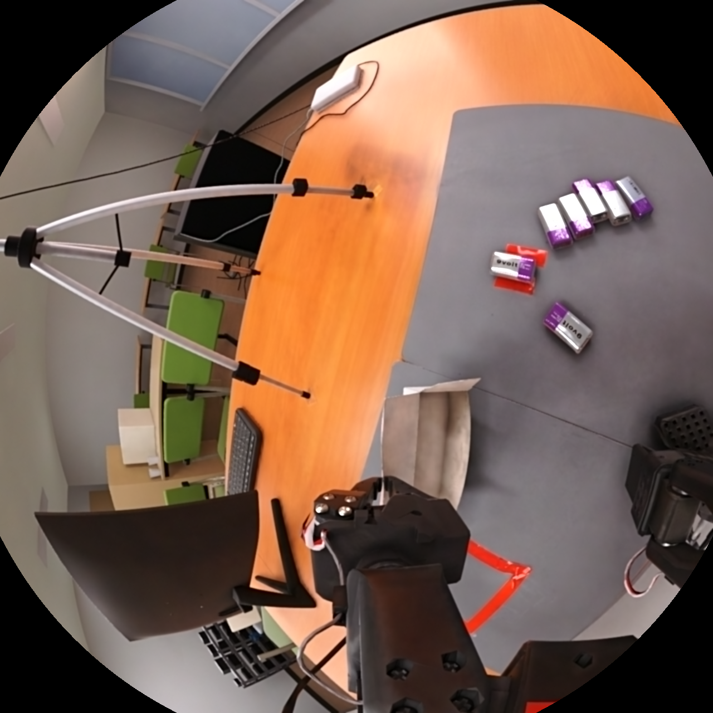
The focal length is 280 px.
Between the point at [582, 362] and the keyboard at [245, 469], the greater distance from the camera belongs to the keyboard at [245, 469].
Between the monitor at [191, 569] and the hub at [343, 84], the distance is 1.025 meters.
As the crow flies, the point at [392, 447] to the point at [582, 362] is 0.199 meters.
